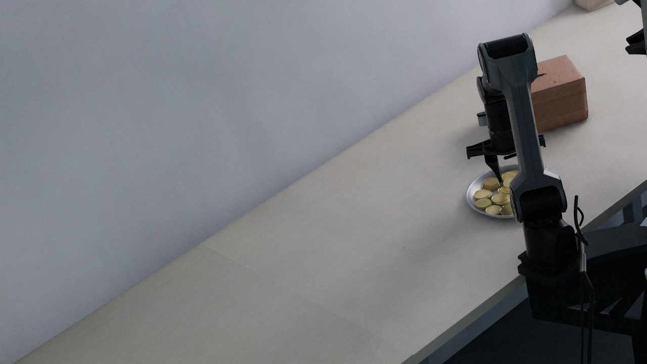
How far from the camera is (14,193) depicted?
2735 mm

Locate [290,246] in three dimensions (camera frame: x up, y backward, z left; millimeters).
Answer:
(-138, -2992, 70)

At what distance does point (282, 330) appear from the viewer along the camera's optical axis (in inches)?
108.03

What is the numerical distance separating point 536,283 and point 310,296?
447mm

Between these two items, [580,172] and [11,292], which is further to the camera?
[580,172]

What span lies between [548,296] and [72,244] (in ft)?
3.144

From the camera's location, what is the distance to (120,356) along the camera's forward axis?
2.786 meters

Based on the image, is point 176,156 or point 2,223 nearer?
point 2,223

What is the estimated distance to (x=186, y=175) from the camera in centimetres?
300.2

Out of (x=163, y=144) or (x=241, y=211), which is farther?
(x=241, y=211)

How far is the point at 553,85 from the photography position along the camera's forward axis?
10.245ft

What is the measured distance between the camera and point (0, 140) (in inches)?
105.65

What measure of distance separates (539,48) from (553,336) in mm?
779

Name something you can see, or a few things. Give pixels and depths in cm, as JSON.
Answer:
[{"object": "light grey plate", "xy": [475, 187], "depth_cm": 302.0}]

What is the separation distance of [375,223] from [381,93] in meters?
0.434

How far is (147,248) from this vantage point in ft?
9.798

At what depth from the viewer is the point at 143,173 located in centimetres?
292.5

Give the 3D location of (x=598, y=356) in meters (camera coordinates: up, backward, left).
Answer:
(-0.449, -3.636, -0.709)
